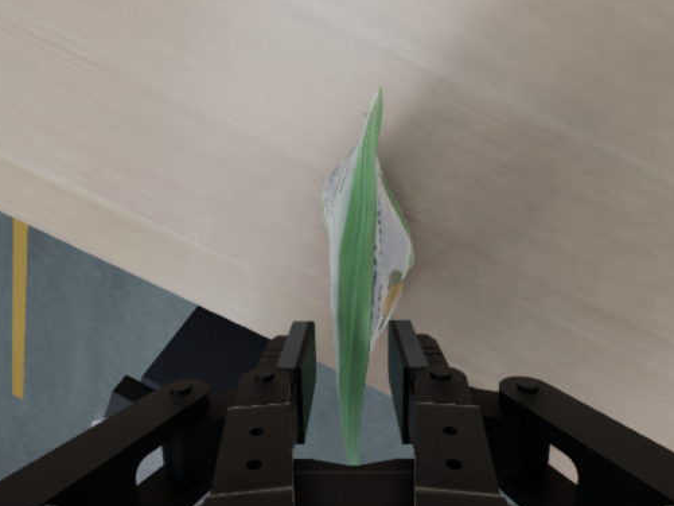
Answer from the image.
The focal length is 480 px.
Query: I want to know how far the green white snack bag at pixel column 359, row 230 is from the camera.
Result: 15.2 centimetres
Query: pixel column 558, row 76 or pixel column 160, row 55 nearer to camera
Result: Pixel column 558, row 76
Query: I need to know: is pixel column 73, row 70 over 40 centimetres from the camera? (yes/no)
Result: No
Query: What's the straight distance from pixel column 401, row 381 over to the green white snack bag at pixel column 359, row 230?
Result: 5.0 centimetres
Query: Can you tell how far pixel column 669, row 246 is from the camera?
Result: 28.0 centimetres
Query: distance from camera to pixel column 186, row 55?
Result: 28.7 centimetres
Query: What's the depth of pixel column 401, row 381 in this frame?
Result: 12.4 centimetres
